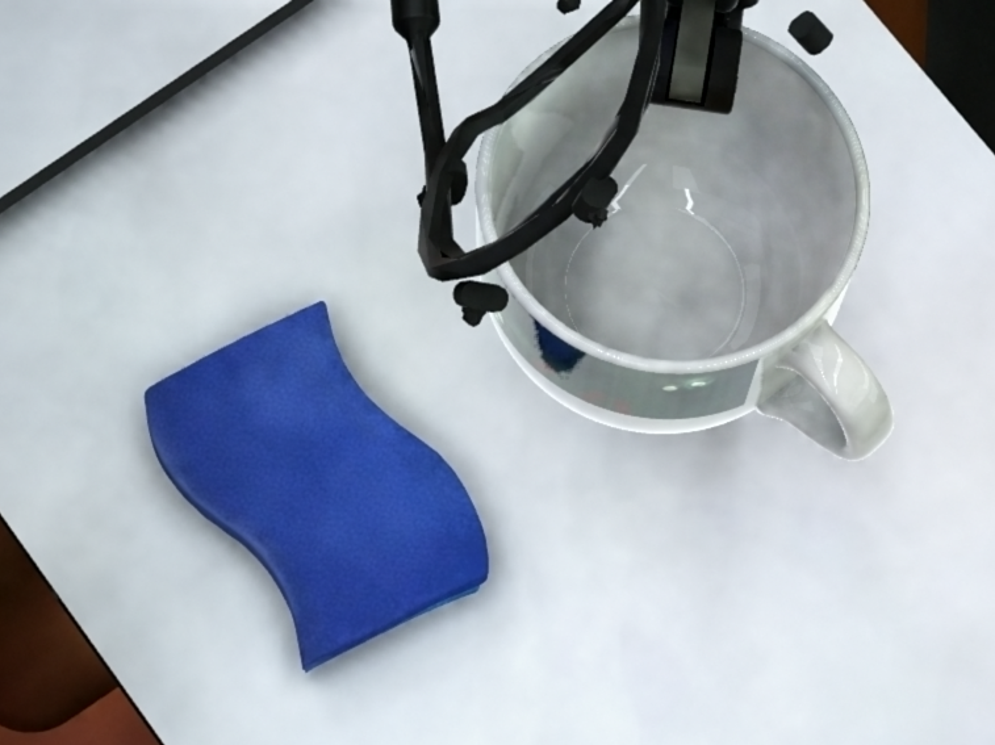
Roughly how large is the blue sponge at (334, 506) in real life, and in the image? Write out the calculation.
True span ~ 11.4 cm
Opposite edges: (222, 347), (412, 618)
Span in the image = sqrt((412 - 222)**2 + (618 - 347)**2) = 331 px
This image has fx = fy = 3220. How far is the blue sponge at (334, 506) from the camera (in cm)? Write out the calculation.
Distance from the camera = focal length * true span / span in the image = 3220 * 11.4 / 331 = 110.9 cm
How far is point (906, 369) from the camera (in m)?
1.102
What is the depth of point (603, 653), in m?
1.056
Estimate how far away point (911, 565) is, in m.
1.075
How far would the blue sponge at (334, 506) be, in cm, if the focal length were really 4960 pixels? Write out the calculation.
Distance from the camera = focal length * true span / span in the image = 4960 * 11.4 / 331 = 170.8 cm
